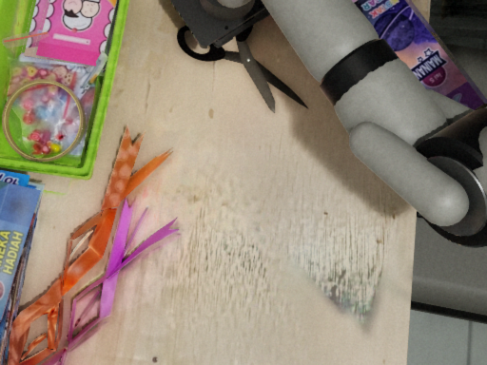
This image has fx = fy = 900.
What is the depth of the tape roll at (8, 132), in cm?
96.5
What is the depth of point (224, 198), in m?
0.957
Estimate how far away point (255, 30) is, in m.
0.997
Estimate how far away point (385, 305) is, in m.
0.921
